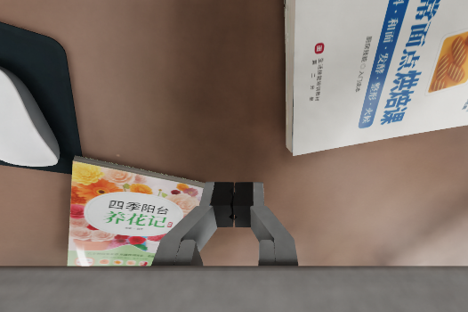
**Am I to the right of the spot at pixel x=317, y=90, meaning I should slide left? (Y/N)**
N

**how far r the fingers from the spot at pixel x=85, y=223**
30.9 centimetres

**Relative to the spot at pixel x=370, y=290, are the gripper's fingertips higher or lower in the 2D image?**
higher

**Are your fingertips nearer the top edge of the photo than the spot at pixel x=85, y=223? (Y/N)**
Y

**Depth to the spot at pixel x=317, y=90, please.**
18.9 centimetres

